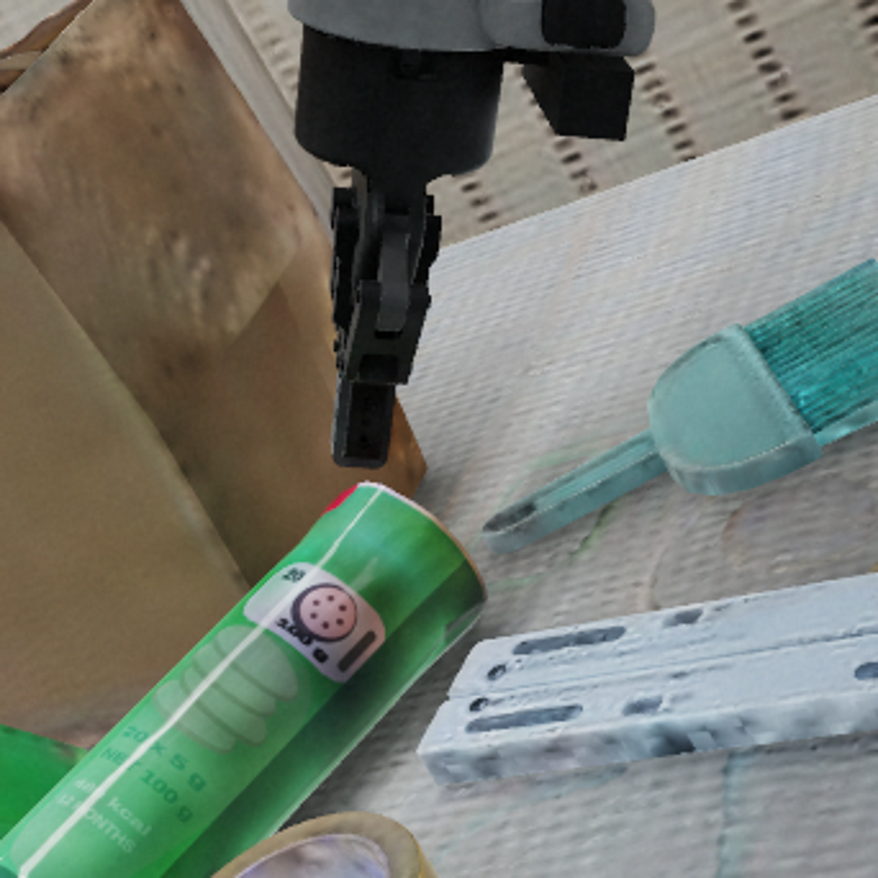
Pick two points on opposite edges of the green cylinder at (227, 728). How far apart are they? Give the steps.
Real size ≈ 6.7 cm
Endpoints: (169, 672), (302, 802)
Size in pixels = √((302 − 169)² + (802 − 672)²) = 186 px
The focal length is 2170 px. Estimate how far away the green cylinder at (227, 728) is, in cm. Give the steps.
Distance from the camera = focal length × real size / size in pixels = 2170 × 6.7 / 186 = 78.2 cm
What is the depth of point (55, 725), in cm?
92.5
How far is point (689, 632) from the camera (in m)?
0.73
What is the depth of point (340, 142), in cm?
78.1
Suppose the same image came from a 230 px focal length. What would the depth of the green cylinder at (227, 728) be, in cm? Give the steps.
Distance from the camera = focal length × real size / size in pixels = 230 × 6.7 / 186 = 8.3 cm
